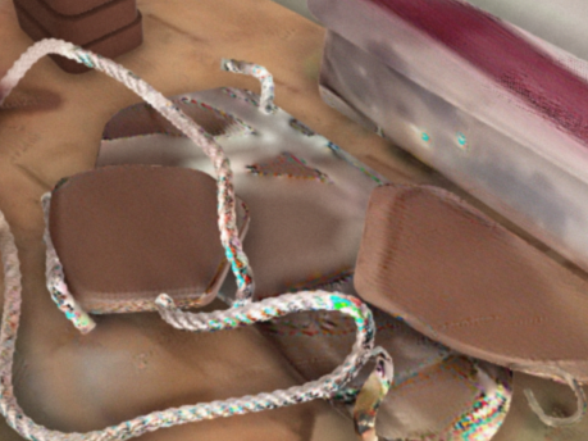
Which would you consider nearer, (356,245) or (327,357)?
(327,357)

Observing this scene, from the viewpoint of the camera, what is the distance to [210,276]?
0.767 feet

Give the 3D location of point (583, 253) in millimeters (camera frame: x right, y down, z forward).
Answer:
(128, 14, 282)

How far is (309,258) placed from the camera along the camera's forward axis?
0.264 meters

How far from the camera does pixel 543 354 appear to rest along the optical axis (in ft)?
0.789

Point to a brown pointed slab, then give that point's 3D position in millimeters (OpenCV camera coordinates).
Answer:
(424,253), at (53, 13, 260)

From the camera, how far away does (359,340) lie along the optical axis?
8.58 inches

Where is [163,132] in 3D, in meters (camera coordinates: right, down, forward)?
(-0.061, -0.041, 0.293)

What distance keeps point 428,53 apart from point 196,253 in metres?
0.125

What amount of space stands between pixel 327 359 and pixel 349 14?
0.470ft

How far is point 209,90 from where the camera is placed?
1.027 feet

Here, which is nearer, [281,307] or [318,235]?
[281,307]

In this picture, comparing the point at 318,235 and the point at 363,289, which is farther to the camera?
the point at 318,235

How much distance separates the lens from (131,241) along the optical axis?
23.7 centimetres

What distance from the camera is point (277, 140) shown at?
300mm

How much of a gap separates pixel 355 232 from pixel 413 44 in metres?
0.082

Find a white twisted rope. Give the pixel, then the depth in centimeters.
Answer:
(1, 227), 25.6 centimeters

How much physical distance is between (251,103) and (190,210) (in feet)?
0.288

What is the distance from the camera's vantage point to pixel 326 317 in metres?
0.251
